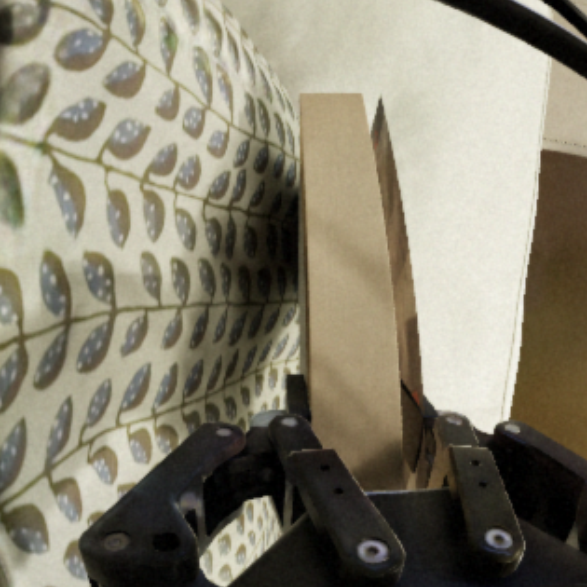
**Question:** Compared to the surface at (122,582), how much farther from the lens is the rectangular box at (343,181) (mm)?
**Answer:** 105 millimeters behind.

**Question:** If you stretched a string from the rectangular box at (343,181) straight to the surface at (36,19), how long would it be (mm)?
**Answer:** ~121 millimeters

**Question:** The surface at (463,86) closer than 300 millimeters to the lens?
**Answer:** No.

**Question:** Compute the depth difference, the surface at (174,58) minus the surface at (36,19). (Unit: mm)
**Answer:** The gap is 59 millimeters.

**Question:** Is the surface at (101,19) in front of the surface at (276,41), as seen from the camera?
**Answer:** Yes.

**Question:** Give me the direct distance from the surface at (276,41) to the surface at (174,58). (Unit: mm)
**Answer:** I get 307 millimeters.

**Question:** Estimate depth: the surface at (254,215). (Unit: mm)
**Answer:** Looks like 211 millimeters.

